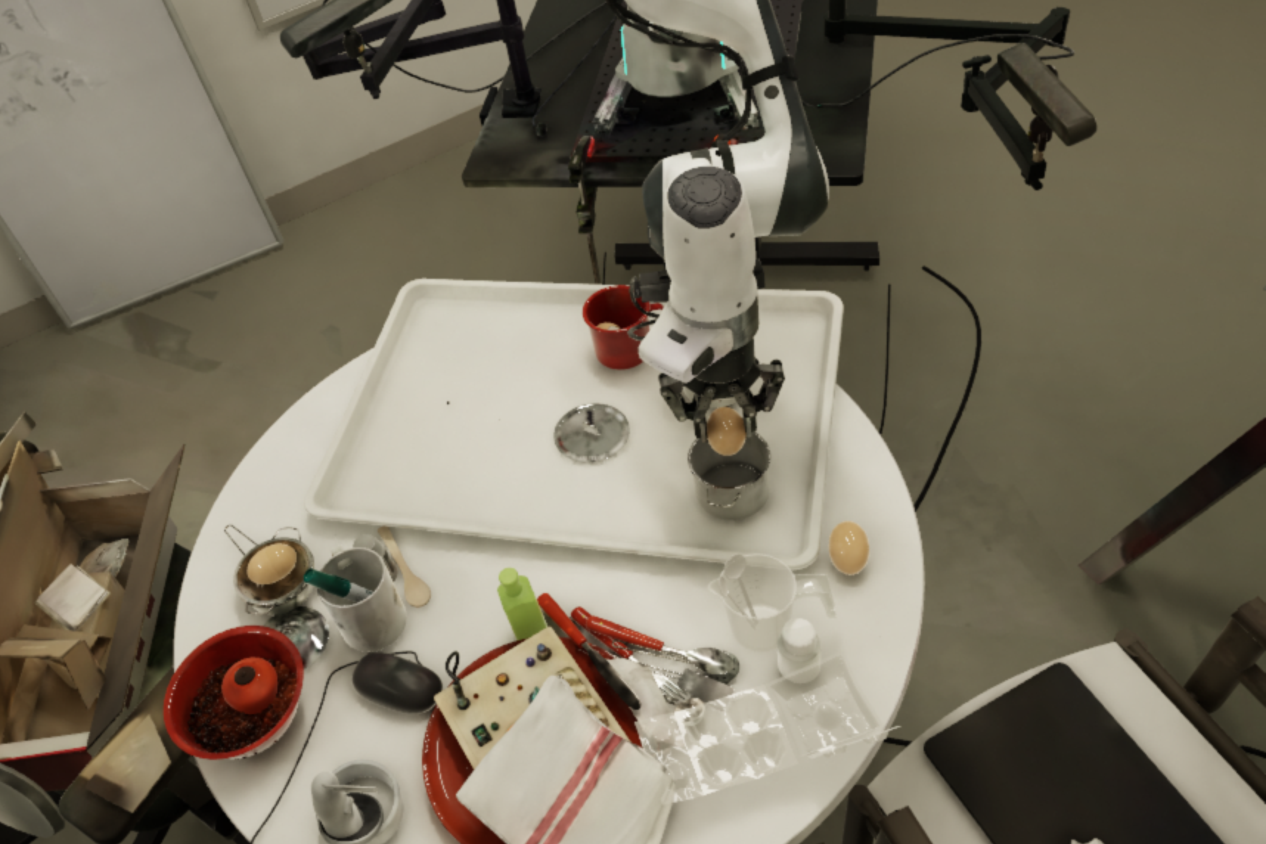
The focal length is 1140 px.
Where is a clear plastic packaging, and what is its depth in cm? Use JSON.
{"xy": [793, 706], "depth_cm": 118.3}
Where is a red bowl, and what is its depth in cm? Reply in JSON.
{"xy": [194, 664], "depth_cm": 132.7}
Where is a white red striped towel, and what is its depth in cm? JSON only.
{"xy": [592, 775], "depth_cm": 111.9}
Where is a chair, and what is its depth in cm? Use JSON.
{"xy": [914, 828], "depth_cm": 120.8}
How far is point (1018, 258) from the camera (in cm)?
257.8
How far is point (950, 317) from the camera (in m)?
2.498
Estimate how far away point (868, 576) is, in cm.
128.8
